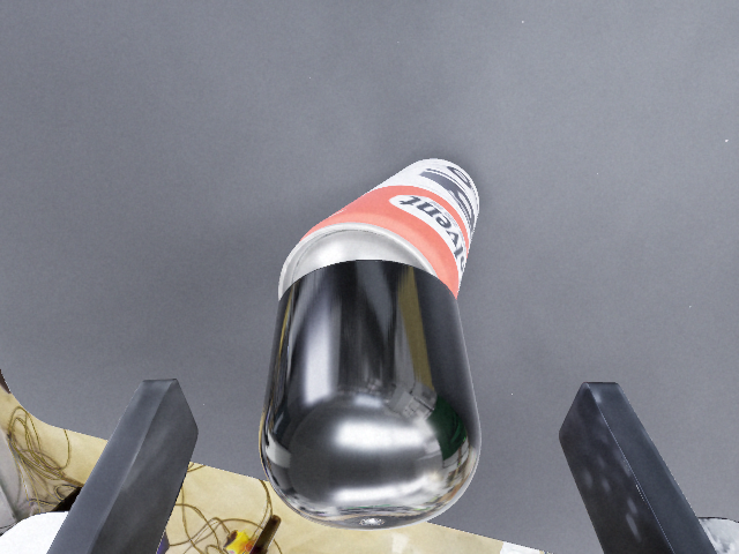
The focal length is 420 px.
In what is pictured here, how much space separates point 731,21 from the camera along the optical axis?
0.591 ft

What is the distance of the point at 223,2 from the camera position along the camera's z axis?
238 millimetres

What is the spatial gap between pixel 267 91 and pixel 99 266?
0.212 metres

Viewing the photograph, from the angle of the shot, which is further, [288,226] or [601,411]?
[288,226]

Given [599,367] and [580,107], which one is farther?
[599,367]

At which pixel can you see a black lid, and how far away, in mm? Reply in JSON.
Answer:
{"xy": [378, 423], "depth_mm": 78}

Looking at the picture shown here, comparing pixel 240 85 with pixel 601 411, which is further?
pixel 240 85

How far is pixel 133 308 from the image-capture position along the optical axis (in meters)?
0.351

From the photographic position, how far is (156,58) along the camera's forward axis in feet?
0.860

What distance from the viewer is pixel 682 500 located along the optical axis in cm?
6.8

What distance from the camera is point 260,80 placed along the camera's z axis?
248 millimetres

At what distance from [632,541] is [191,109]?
296 millimetres

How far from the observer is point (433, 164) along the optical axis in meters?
0.212

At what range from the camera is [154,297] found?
339mm

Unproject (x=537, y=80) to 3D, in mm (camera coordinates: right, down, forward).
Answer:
(84, -98, 208)

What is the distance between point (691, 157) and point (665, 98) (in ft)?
0.102

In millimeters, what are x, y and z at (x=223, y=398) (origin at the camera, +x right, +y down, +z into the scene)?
(-126, 105, 360)

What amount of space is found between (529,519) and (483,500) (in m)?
0.035
